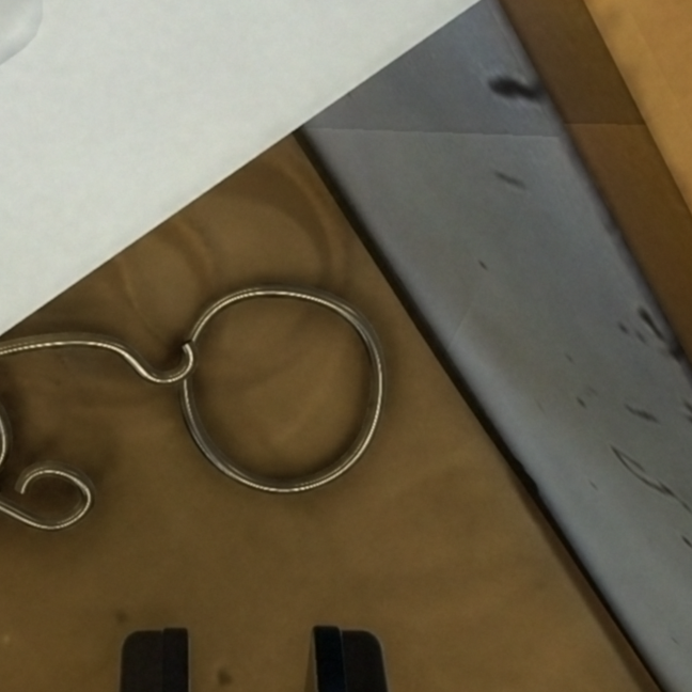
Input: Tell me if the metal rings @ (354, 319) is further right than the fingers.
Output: Yes.
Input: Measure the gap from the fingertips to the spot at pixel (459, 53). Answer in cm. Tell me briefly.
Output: The fingertips are 7.2 centimetres from the spot at pixel (459, 53).
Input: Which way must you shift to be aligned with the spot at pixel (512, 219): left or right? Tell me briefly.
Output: It's right for the spot at pixel (512, 219).
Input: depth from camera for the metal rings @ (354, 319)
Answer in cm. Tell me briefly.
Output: Maybe 17.1 centimetres.
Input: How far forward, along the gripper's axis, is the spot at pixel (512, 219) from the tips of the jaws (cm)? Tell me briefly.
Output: Approx. 2.2 centimetres.
